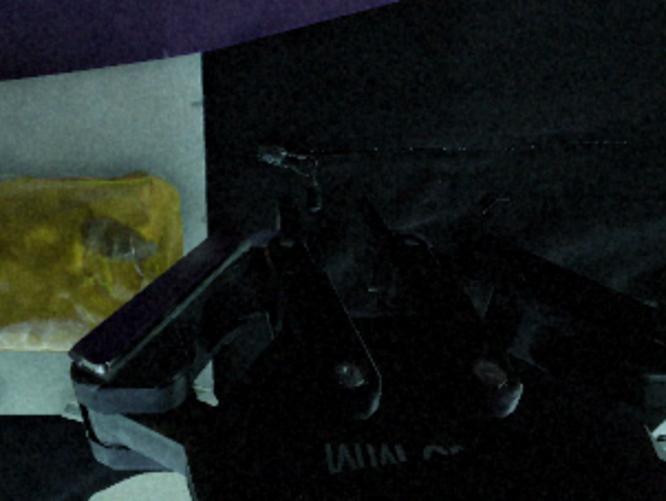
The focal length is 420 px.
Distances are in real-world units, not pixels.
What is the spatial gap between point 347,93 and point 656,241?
191mm

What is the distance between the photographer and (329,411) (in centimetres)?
7.6

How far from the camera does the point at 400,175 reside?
8.65 inches

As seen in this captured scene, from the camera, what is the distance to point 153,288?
0.302 ft

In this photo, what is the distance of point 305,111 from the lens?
19.4 cm

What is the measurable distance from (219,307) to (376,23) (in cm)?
14.5

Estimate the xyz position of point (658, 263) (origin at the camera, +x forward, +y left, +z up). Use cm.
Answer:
(27.6, -17.4, -0.4)

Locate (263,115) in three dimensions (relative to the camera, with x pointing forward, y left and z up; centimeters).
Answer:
(19.5, 3.7, 6.7)

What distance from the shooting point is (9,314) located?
0.141 m

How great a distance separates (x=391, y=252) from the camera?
0.130 metres

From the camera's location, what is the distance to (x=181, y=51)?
0.523 feet

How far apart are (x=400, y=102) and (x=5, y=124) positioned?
0.180 metres

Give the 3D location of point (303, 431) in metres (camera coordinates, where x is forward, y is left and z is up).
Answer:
(0.074, 0.007, -0.030)

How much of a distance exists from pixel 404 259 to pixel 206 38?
0.118 metres

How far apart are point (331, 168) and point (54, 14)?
0.135 meters

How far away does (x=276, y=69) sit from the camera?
0.617 ft

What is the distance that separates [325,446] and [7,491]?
0.309 metres

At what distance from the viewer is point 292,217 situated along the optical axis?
0.148m
